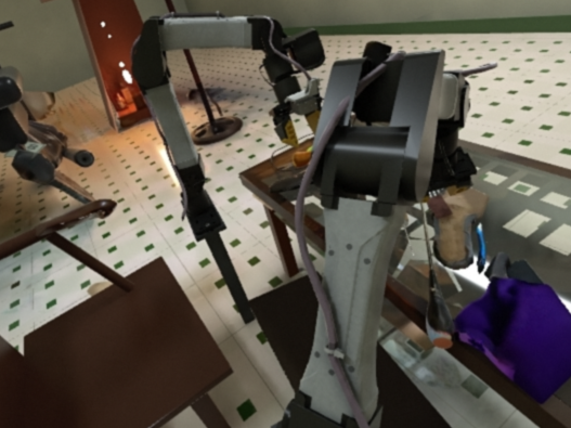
> closest to cam between the tan insole @ (454, 240) and the purple cloth @ (535, 322)?
purple cloth
> closest to cam between the long screwdriver @ (438, 310) and the machine @ (2, 99)?
long screwdriver
> closest to cam between the point at (481, 321) and the point at (374, 158)?
point at (374, 158)
> closest to cam between the point at (341, 260) and the point at (518, 329)?
point at (341, 260)
